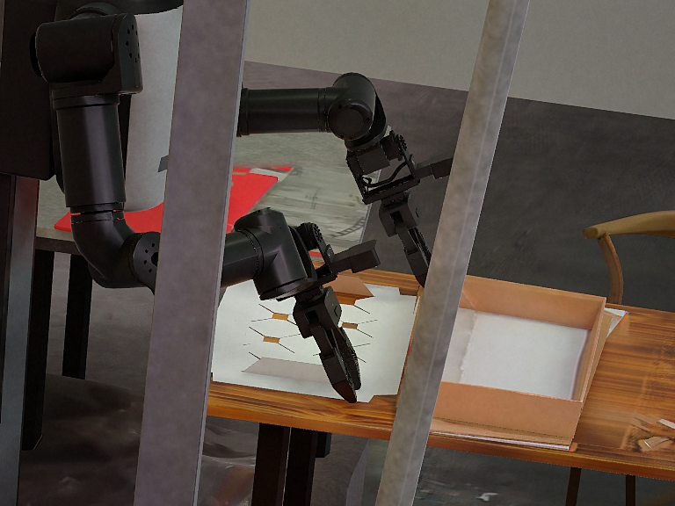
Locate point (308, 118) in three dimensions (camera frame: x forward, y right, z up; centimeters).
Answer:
(430.2, -4.9, 22.3)

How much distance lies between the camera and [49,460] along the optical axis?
4959mm

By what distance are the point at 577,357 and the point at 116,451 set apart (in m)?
1.109

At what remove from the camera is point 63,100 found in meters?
3.602

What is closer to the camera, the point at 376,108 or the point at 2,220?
the point at 2,220

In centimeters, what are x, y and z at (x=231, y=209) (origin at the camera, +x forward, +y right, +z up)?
(475.4, -19.3, 7.9)

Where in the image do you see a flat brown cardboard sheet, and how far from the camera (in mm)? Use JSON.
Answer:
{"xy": [450, 429], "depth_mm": 3894}

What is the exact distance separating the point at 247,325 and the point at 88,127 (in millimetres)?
716

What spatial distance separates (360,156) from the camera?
4.342 m

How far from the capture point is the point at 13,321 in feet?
13.198

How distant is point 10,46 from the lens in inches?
149.99

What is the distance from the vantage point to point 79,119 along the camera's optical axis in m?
3.598

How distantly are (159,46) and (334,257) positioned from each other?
0.435m

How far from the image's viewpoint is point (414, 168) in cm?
434.5

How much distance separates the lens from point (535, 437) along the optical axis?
12.786 ft

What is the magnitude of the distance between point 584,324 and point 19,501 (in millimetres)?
1204

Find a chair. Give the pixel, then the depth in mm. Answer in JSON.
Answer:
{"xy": [642, 221], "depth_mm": 5069}

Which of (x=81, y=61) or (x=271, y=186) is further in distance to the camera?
(x=271, y=186)

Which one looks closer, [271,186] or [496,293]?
[496,293]
